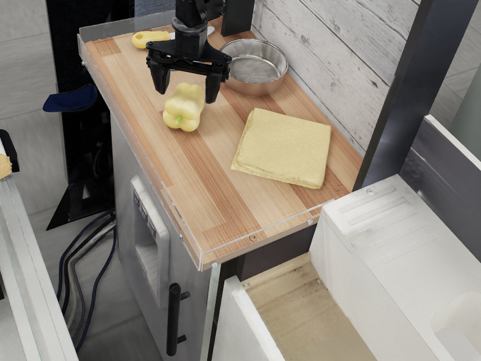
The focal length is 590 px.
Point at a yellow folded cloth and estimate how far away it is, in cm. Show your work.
Position in the image: (295, 138)
Edge pixels: (240, 137), (327, 159)
Apparent span = sqrt((327 - 240)**2 + (159 - 137)**2) = 90 px
Actual span ~ 10.9 cm
Distance from the camera = focal length * actual span / apparent span = 590 * 10.9 / 90 = 71.5 cm
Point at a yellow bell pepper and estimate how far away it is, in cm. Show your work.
Position in the image: (179, 107)
Edge pixels: (178, 128), (189, 84)
Apparent span = sqrt((189 - 178)**2 + (128 - 84)**2) = 45 px
Actual span ~ 5.8 cm
Distance from the camera = focal length * actual span / apparent span = 590 * 5.8 / 45 = 76.0 cm
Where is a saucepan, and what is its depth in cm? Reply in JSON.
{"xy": [268, 67], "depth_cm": 84.2}
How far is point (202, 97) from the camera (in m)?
0.735
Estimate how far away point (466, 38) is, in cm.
190.2
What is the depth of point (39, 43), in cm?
164.8
